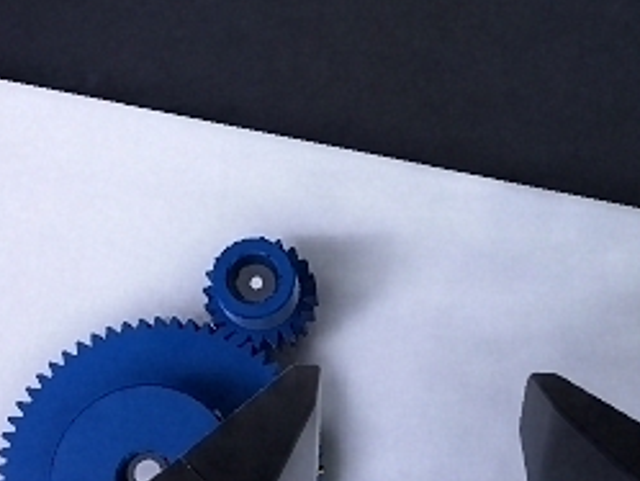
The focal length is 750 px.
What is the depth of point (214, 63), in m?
0.176
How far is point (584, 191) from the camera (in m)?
0.173
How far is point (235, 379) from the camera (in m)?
0.146
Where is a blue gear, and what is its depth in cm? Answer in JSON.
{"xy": [268, 317], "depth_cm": 13.9}
